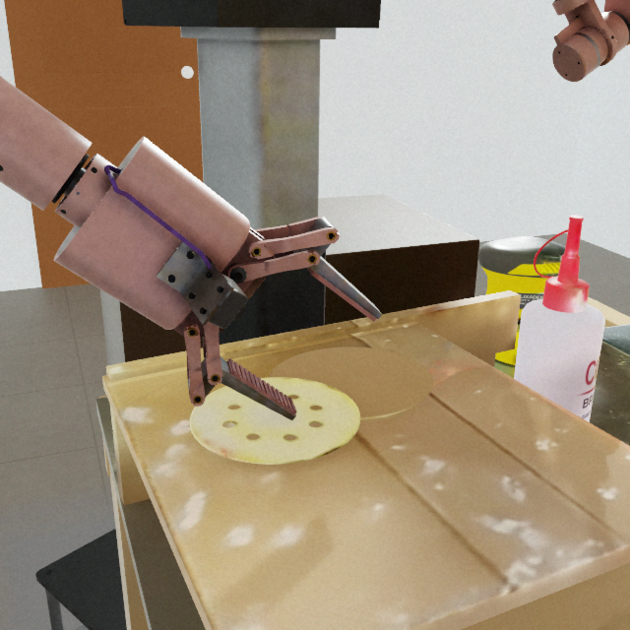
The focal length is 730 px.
Which one is closer up, the white glue bottle located at <572, 357> or the spot at <583, 42>? Answer: the white glue bottle located at <572, 357>
Guess how far the spot at <103, 380> is from the lens. Answer: 57.4 centimetres
Tell me how far into the scene the spot at <256, 196> sits, measured from the camera. Answer: 95.8 centimetres
